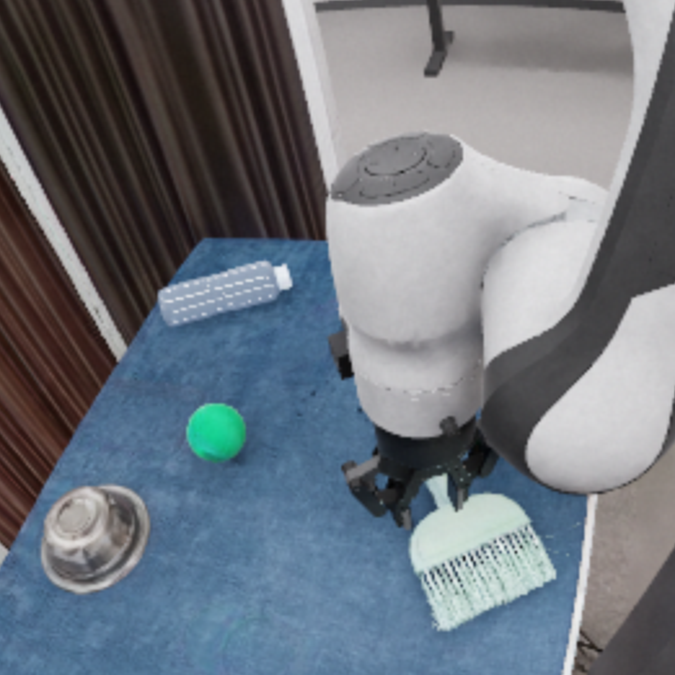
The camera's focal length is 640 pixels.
### From this vantage point, how far off is the light green hand brush at (495, 513), in millimeters? Return JSON.
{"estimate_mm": 586}

### What depth would a depth sensor at the camera report for the green ball at (215, 435), in millimeters? Return JSON.
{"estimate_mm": 648}

### In this photo, does the spot at (78, 598) lie less than 940 millimeters from the point the shot was taken from? Return JSON.
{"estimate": true}

### Estimate the distance from the camera to the clear plastic bottle at (228, 290). Answer in millimeters. Return JSON.
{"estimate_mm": 829}

